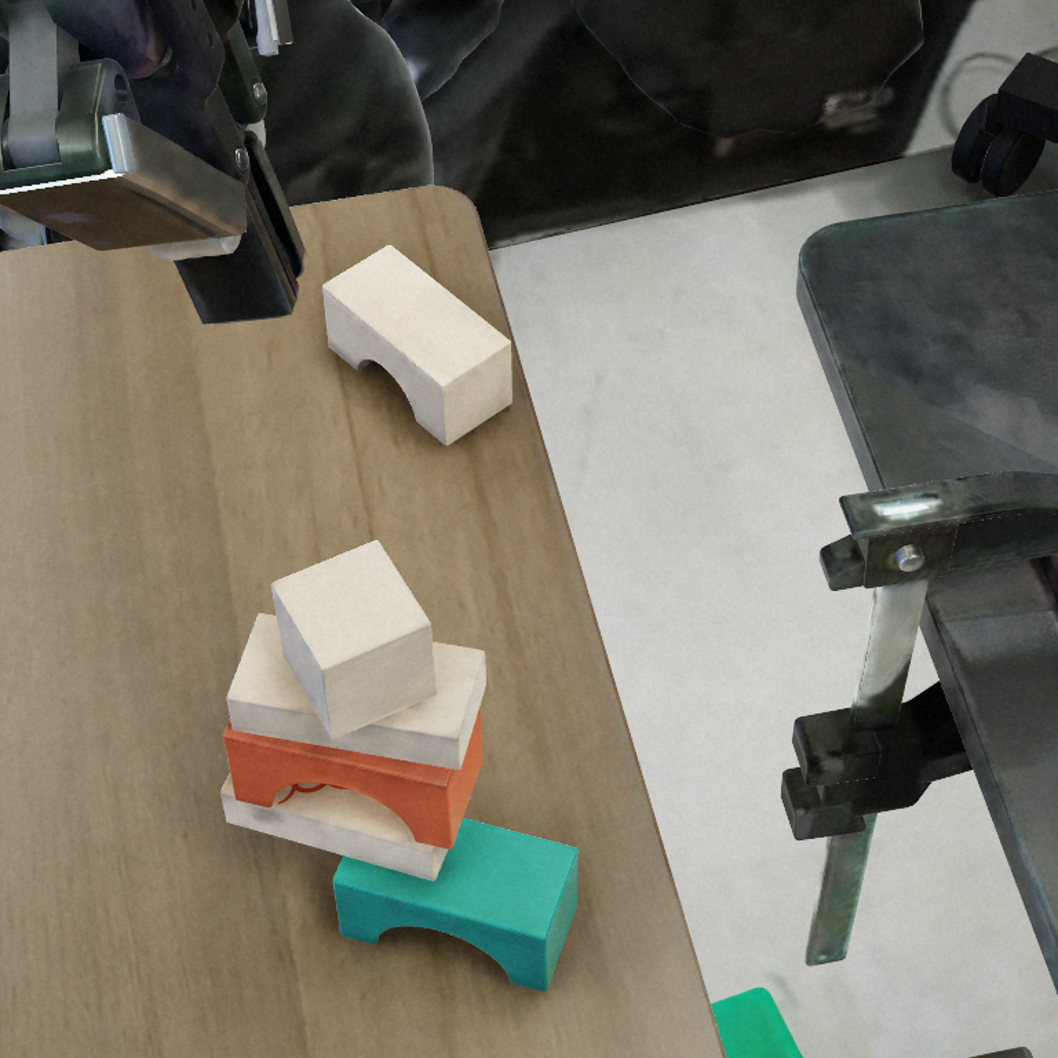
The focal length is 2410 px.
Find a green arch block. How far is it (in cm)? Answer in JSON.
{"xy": [478, 875], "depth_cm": 63.9}
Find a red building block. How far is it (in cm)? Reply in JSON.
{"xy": [273, 769], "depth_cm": 62.0}
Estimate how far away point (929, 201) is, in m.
1.878
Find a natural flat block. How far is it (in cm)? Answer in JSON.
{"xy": [266, 699], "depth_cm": 60.3}
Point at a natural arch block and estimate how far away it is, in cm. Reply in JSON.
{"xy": [360, 312], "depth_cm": 77.4}
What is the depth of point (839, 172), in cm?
190.2
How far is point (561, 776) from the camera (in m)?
0.695
